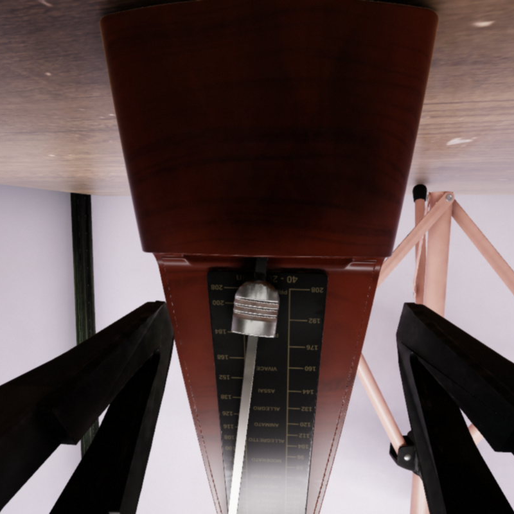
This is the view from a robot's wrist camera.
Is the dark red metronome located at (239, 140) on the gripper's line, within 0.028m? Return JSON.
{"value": false}
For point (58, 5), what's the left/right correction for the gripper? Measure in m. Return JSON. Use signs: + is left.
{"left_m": 0.060}
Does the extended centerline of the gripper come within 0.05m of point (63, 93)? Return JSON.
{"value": false}
